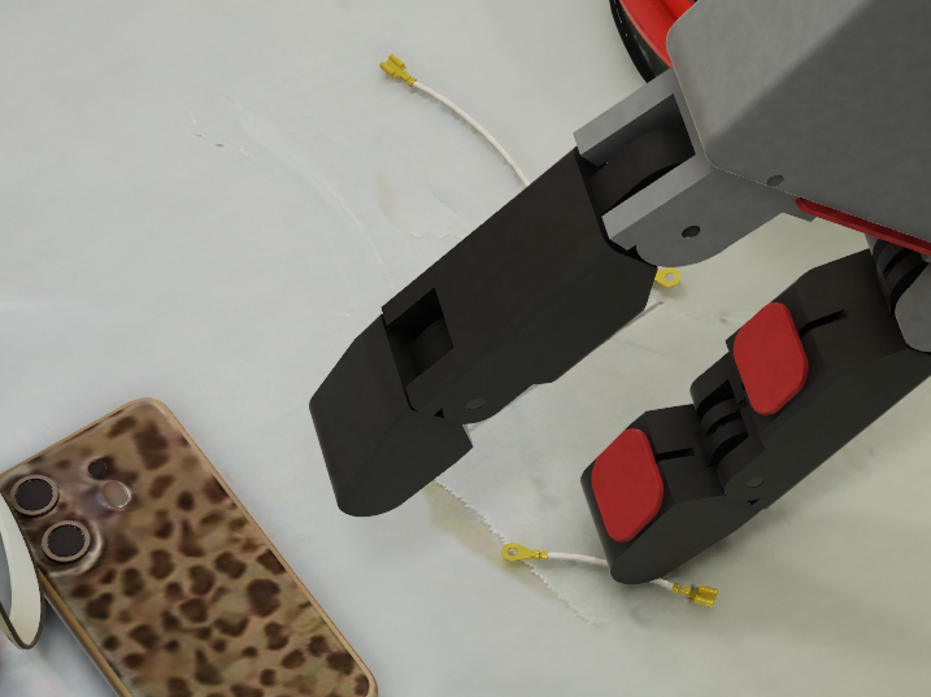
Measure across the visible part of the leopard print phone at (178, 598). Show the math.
True span ≈ 7.5 cm
Endpoints: (92, 662), (267, 535)
Apparent span = √((267 - 92)² + (662 - 535)²) = 216 px
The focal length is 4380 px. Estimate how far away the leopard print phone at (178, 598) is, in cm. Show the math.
Distance = focal length · true span / apparent span = 4380 · 7.5 / 216 = 152.1 cm
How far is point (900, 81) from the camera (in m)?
1.28
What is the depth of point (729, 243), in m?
1.33
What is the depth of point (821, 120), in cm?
128.5
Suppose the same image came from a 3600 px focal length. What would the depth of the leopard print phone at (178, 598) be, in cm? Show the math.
Distance = focal length · true span / apparent span = 3600 · 7.5 / 216 = 125.0 cm
